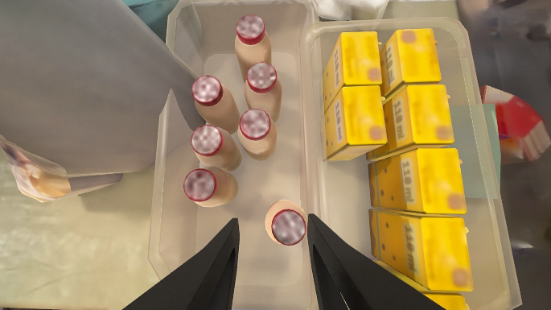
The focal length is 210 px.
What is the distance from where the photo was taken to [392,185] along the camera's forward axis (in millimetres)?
196

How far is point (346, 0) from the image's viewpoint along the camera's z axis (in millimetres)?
254

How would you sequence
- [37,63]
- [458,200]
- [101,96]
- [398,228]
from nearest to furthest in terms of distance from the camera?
[37,63], [101,96], [458,200], [398,228]

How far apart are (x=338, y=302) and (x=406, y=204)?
12.2 centimetres

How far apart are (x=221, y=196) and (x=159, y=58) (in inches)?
4.93

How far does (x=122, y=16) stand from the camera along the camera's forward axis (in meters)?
0.134

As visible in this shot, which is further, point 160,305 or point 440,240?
point 440,240

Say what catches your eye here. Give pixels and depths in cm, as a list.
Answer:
- small drink bottle (284, 214): 15.7 cm
- yellow drink carton (394, 242): 18.6 cm

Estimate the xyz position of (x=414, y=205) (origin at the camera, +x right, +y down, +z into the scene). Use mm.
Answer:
(105, 39, 166)

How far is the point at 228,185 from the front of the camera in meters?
0.183

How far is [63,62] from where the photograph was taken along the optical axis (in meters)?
0.109

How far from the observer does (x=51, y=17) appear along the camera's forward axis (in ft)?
0.328

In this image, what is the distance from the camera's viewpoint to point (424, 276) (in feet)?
0.493

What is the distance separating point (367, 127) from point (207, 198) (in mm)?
134

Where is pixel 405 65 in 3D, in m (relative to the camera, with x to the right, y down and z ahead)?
(0.104, -0.072, 0.177)

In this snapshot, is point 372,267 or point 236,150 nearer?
point 372,267

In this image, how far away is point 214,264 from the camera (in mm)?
68

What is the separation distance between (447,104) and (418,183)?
6.7 cm
